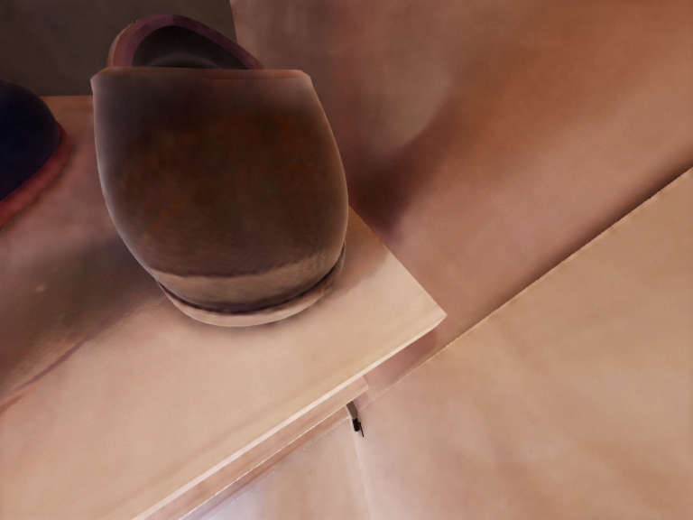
- How do point <462, 439> and the dark brown slipper at pixel <195, 192> compare, which is closer to the camera?
- The dark brown slipper at pixel <195, 192>
- What's the distance to point <36, 68> from the camera position?
- 0.190m
- Out of point <320, 237> and point <408, 424>, which is closer in?
- Point <320, 237>
- Let me check the distance from point <408, 424> to the dark brown slipper at pixel <195, 192>.
- 0.194m
